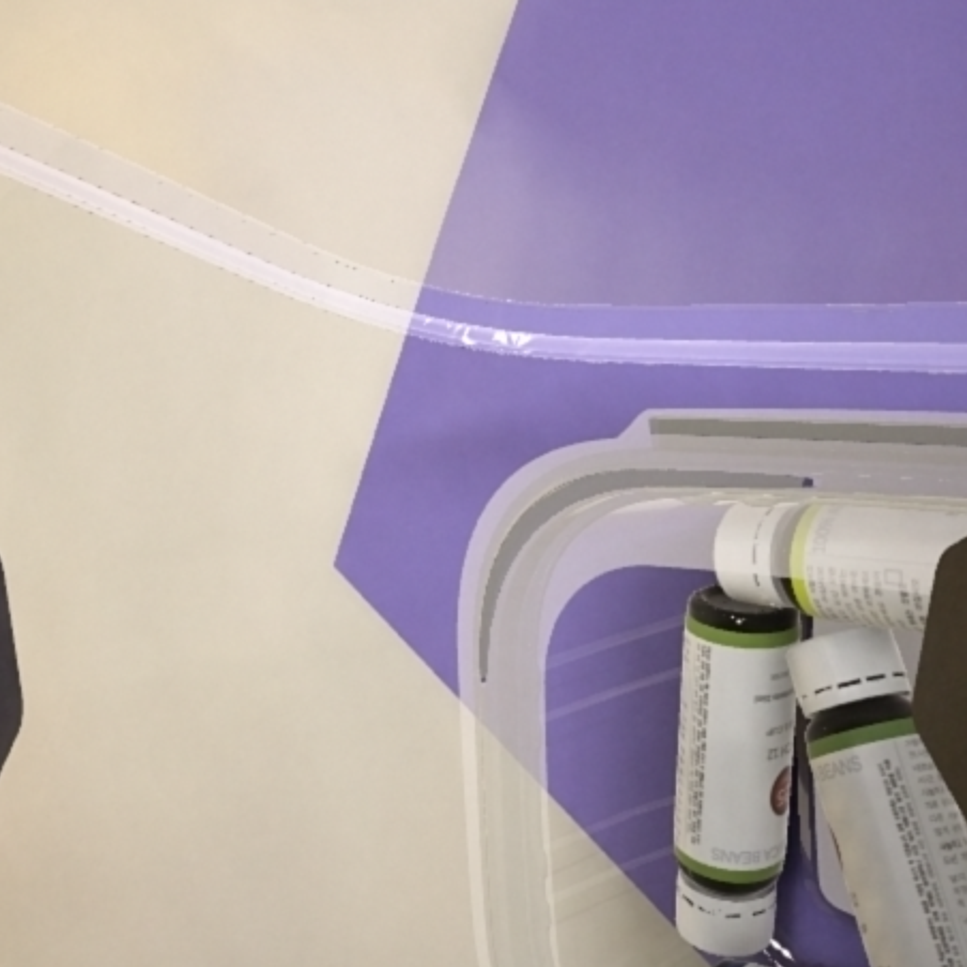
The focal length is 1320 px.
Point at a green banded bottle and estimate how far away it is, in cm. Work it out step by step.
Pixel: (728, 754)
Edge pixels: (678, 768), (791, 774)
Span in pixels = √((791 - 678)² + (774 - 768)²) = 113 px
True span ≈ 2.4 cm
Depth = focal length · true span / span in pixels = 1320 · 2.4 / 113 = 28.0 cm
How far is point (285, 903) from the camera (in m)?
0.454
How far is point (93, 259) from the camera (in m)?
0.493
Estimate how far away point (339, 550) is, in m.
0.404
